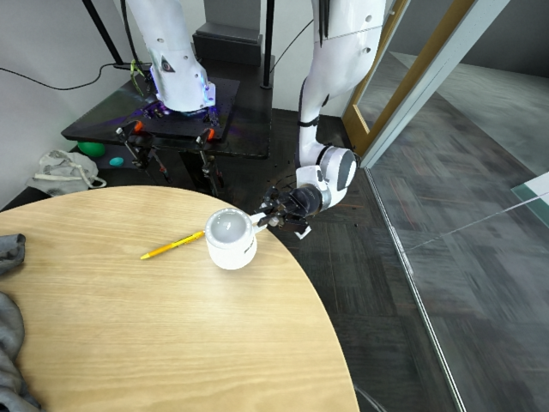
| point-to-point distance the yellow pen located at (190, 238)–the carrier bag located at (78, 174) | 1.571 metres |
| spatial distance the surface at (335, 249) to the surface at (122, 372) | 1.181 metres |
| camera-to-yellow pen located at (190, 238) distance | 0.365 metres |
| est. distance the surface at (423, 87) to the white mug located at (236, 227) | 1.662 metres |
